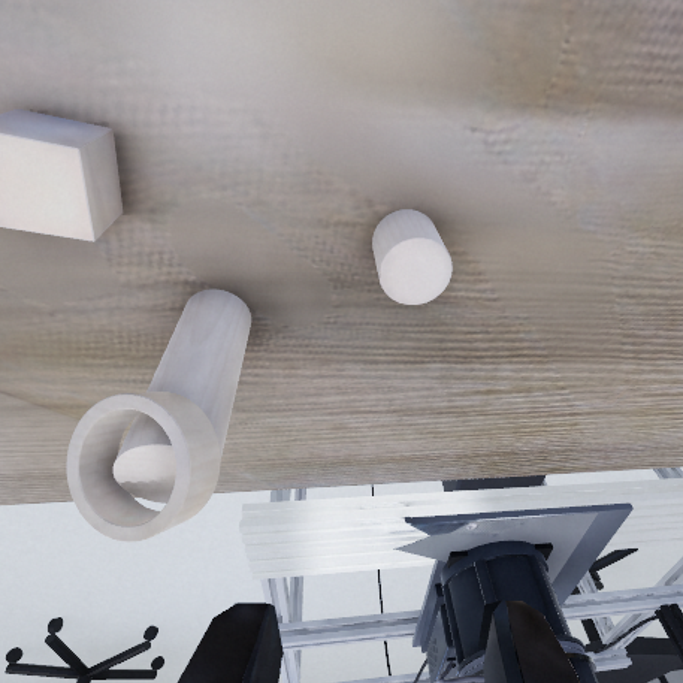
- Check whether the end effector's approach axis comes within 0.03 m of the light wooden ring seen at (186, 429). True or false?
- False
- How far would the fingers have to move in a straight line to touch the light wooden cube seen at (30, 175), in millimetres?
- roughly 166 mm
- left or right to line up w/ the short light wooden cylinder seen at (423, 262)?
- Right for the short light wooden cylinder seen at (423, 262).
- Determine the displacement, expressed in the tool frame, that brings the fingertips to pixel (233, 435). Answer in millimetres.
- The fingertips will meet pixel (233, 435) after a gripper-frame move of 89 mm left, 48 mm down and 140 mm forward.
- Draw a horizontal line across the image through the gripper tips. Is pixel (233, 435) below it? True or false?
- False.
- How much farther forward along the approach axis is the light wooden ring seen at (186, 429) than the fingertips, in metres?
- It's 0.032 m.
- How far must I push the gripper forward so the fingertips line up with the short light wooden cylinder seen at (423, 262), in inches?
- Roughly 3.9 in.
